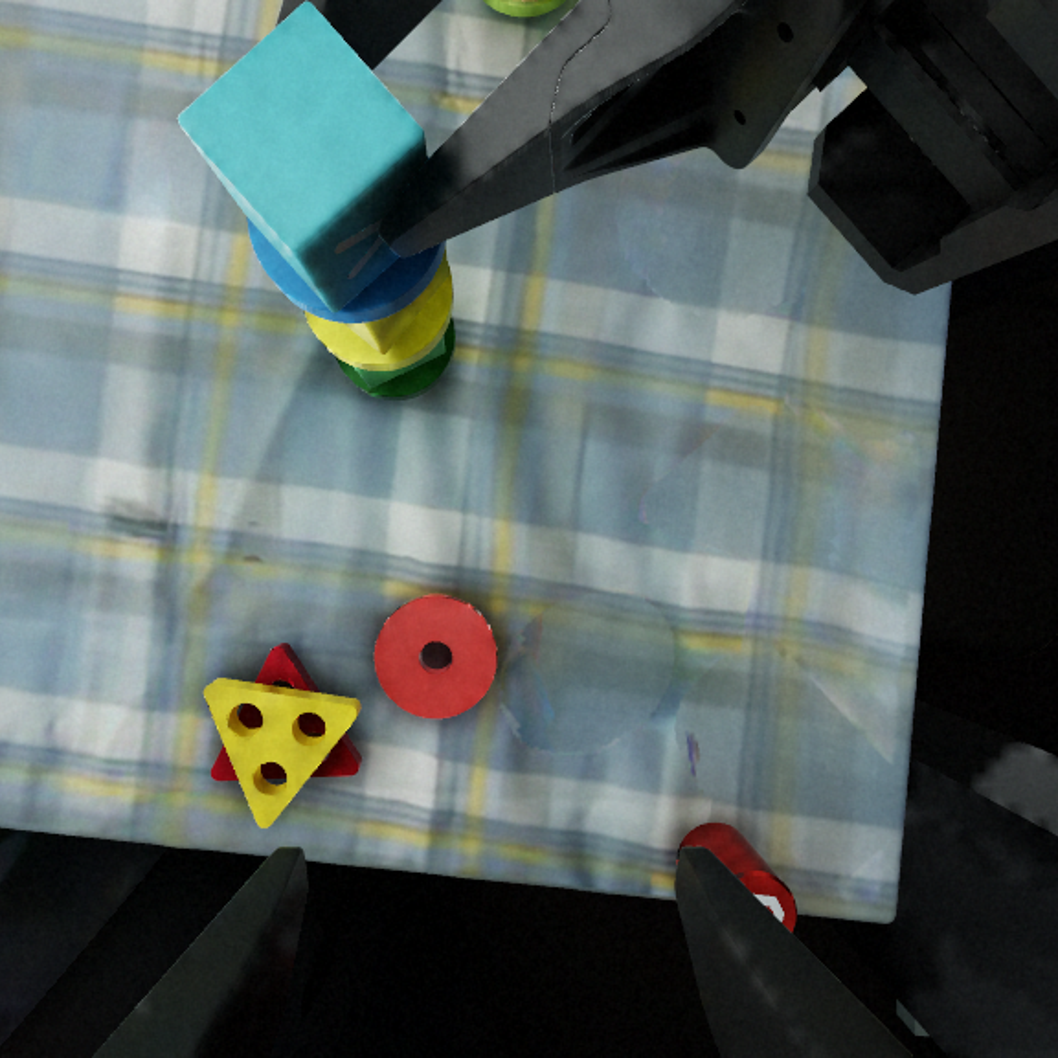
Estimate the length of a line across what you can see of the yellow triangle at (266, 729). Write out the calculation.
Actual size ~ 4.6 cm
Edges: (209, 684), (315, 768)
Size in pixels = sqrt((315 - 209)**2 + (768 - 684)**2) = 135 px
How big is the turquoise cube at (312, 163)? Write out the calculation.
Actual size ~ 3.4 cm
Edges: (249, 220), (392, 93)
Size in pixels = sqrt((392 - 249)**2 + (220 - 93)**2) = 191 px
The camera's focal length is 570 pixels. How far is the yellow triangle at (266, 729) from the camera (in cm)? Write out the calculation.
Distance = focal length * actual size / size in pixels = 570 * 4.6 / 135 = 19.4 cm
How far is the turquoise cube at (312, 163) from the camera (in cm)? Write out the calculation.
Distance = focal length * actual size / size in pixels = 570 * 3.4 / 191 = 10.1 cm
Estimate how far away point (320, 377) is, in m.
0.21
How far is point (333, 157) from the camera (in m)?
0.10
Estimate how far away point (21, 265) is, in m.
0.21
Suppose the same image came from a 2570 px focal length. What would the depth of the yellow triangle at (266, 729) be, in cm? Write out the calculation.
Distance = focal length * actual size / size in pixels = 2570 * 4.6 / 135 = 87.6 cm
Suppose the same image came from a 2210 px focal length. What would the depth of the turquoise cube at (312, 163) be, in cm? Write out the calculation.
Distance = focal length * actual size / size in pixels = 2210 * 3.4 / 191 = 39.3 cm
